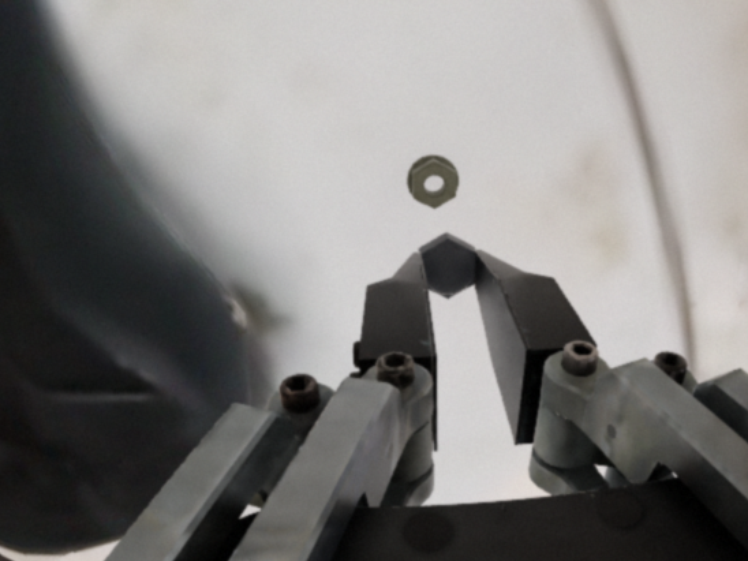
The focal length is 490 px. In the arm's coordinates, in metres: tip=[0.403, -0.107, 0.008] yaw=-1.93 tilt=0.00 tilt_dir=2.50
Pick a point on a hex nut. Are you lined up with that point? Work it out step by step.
Hex nut: at (422, 172)
Going straight down, the gripper lands at: (435, 212)
Offset right in the picture ≈ -0.004 m
Offset up in the picture ≈ 0.017 m
Picture right, in the arm's axes = (cos(yaw), sin(yaw)) = (cos(-1.93), sin(-1.93)) = (-0.352, -0.936)
Picture up, in the arm's axes = (-sin(yaw), cos(yaw)) = (0.936, -0.352)
Move = offset right · picture right + offset up · picture up = -0.004 · (-0.352, -0.936) + 0.017 · (0.936, -0.352) = (0.017, -0.002) m
Goal = tip + move = (0.403, -0.107) + (0.017, -0.002) = (0.420, -0.109) m
Length of the move = √(0.017² + (-0.002)²) = 0.017 m
Lined up (within 0.02 m)? 0.017 < 0.02, so yes
